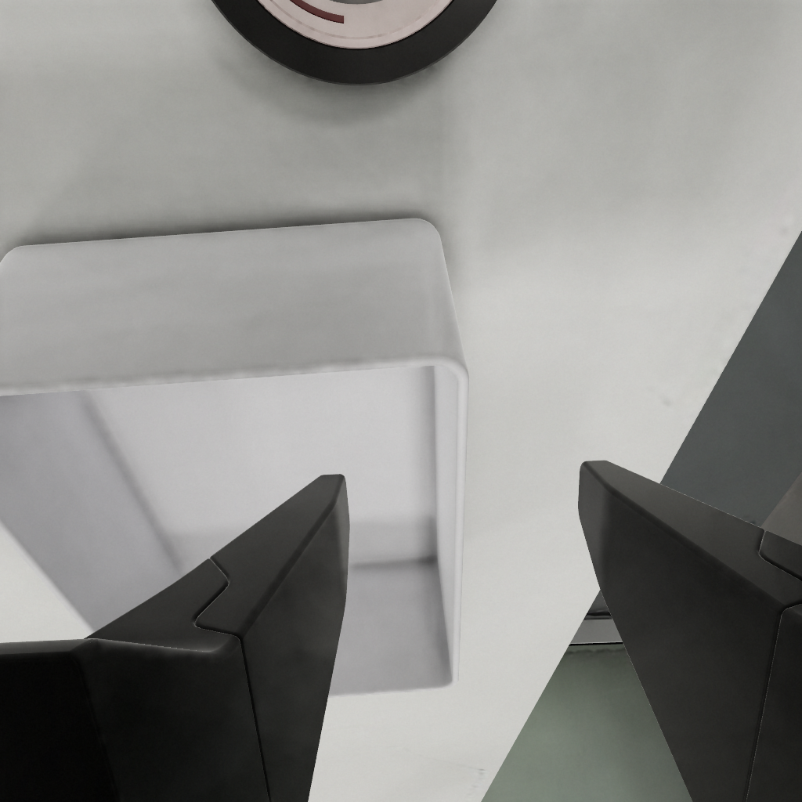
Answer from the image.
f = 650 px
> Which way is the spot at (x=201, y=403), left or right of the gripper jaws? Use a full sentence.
In this image, the spot at (x=201, y=403) sits on the gripper's left.
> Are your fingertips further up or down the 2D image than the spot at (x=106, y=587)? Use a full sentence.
The fingertips are further up in the 2D image.
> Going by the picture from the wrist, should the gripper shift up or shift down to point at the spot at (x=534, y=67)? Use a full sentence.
In the wrist camera frame, the gripper points at the spot at (x=534, y=67) by going up.
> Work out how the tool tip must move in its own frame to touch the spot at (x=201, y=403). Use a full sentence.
The TCP reaches the spot at (x=201, y=403) after a tool-frame translation of 2.7 inches to the left, 0.6 inches down and 3.2 inches forward.
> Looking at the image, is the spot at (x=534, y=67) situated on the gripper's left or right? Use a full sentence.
Compared with the jaws, the spot at (x=534, y=67) is off to the right.
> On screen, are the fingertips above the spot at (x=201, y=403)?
No.
